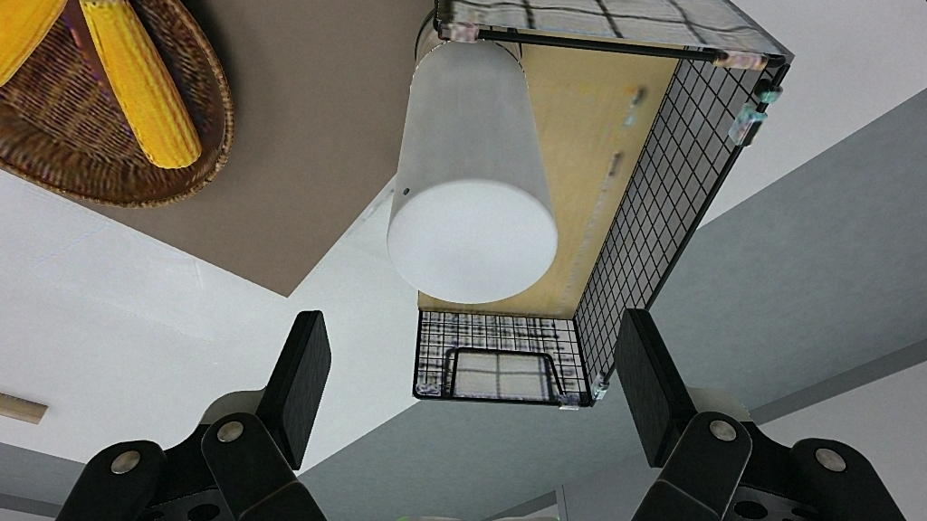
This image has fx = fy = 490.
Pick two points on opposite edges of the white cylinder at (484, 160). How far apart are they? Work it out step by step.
Real size ≈ 5.7 cm
Edges: (401, 148), (544, 170)
Size in the image = √((544 − 401)² + (170 − 148)²) = 145 px
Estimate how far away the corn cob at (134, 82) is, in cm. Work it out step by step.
Real size ≈ 4.8 cm
Edges: (114, 92), (165, 67)
Size in the image = √((165 − 114)² + (92 − 67)²) = 57 px
Depth = focal length × real size / size in the image = 490 × 4.8 / 57 = 41.3 cm
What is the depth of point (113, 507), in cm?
8.7
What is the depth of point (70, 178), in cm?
52.7
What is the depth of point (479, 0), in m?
0.224
